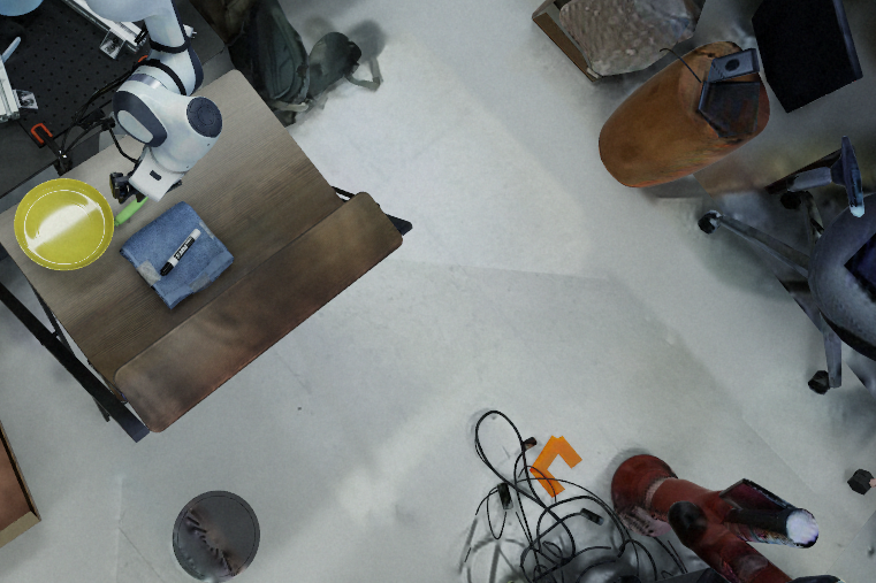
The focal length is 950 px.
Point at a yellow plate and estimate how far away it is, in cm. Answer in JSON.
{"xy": [73, 227], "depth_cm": 182.9}
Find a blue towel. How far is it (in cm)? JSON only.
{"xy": [197, 262], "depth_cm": 192.7}
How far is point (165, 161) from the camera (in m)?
1.611
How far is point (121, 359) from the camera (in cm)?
185.2
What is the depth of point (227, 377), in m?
1.768
